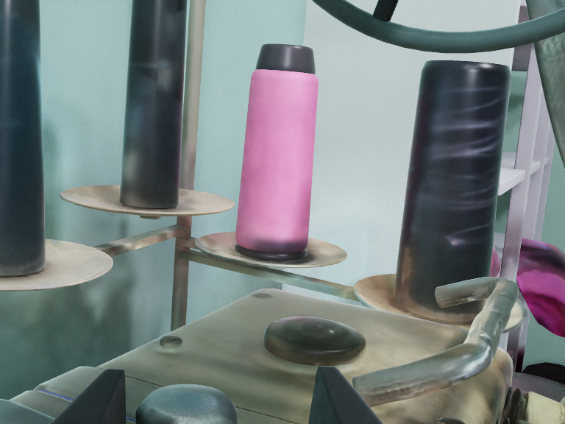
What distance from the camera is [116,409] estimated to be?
0.10m

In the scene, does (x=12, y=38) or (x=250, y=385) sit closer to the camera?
(x=250, y=385)

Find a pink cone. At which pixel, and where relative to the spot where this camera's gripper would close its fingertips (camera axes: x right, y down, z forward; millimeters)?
(283,221), offset (11, -22, 423)

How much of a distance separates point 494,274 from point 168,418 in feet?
4.09

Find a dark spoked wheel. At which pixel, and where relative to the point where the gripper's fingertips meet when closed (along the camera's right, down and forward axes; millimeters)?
(458,43), offset (48, -66, 34)

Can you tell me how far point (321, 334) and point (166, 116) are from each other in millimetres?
305

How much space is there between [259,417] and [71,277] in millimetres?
272

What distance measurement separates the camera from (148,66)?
0.47 m

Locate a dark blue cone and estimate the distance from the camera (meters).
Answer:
[7,241], 0.390 meters

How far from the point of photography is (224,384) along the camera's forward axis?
0.19 m

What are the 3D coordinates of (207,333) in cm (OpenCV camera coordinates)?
(-2.5, 4.1, 22.9)

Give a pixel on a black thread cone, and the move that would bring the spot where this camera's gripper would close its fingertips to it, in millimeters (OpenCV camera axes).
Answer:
(151, 140), offset (-81, -80, 364)

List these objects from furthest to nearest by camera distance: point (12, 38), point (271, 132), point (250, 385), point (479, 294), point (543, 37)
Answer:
1. point (271, 132)
2. point (12, 38)
3. point (479, 294)
4. point (250, 385)
5. point (543, 37)

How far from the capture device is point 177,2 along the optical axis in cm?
46.9

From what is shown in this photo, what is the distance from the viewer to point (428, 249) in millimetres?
469

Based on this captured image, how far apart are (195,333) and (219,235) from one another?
376mm

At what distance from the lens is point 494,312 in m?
0.20

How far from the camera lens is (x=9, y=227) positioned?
1.277 feet

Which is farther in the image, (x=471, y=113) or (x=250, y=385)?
(x=471, y=113)

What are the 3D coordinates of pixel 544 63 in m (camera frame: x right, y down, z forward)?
(0.058, -0.033, 0.153)

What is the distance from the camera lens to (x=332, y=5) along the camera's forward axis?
155mm
